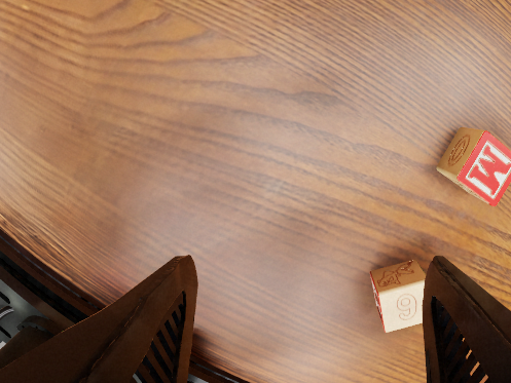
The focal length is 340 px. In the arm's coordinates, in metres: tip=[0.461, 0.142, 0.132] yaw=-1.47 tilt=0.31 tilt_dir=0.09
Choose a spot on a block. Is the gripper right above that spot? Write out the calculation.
Block: pixel (396, 296)
Where the gripper would land: (309, 196)
Gap right in the picture ≈ 0.048 m
Gap up in the picture ≈ -0.047 m
Picture right, in the arm's axes = (cos(yaw), sin(yaw)) = (cos(-1.47), sin(-1.47)) = (0.101, -0.995)
Picture up, in the arm's axes = (-sin(yaw), cos(yaw)) = (0.995, 0.101)
Move = gap right * picture right + gap up * picture up = 0.048 * (0.101, -0.995) + (-0.047) * (0.995, 0.101) = (-0.042, -0.053) m
Target = tip + move = (0.461, 0.142) + (-0.042, -0.053) = (0.419, 0.089) m
Distance to move = sqrt((-0.042)^2 + (-0.053)^2) = 0.068 m
Lined up (within 0.02 m)? 0.068 >= 0.02, so no
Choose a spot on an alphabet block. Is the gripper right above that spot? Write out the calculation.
Alphabet block: pixel (481, 152)
Where the gripper would land: (309, 196)
Gap right in the picture ≈ 0.086 m
Gap up in the picture ≈ 0.033 m
Picture right, in the arm's axes = (cos(yaw), sin(yaw)) = (cos(-1.47), sin(-1.47)) = (0.101, -0.995)
Picture up, in the arm's axes = (-sin(yaw), cos(yaw)) = (0.995, 0.101)
Move = gap right * picture right + gap up * picture up = 0.086 * (0.101, -0.995) + 0.033 * (0.995, 0.101) = (0.042, -0.082) m
Target = tip + move = (0.461, 0.142) + (0.042, -0.082) = (0.503, 0.060) m
Distance to move = sqrt(0.042^2 + (-0.082)^2) = 0.092 m
Lined up (within 0.02 m)? 0.092 >= 0.02, so no
